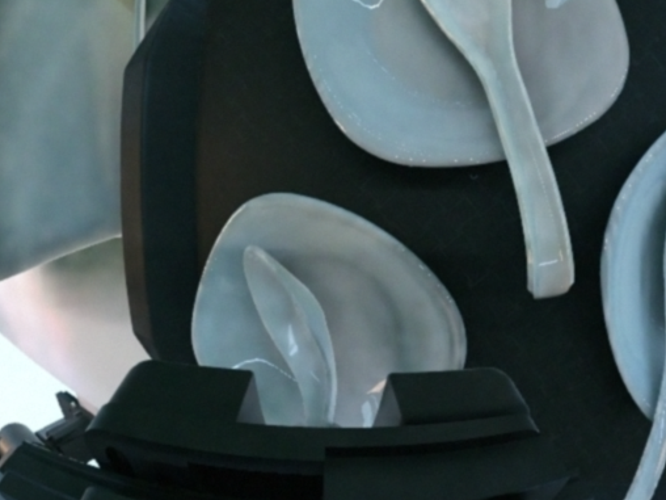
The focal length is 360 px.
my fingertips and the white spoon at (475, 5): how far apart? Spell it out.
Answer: one hundred ninety-six millimetres
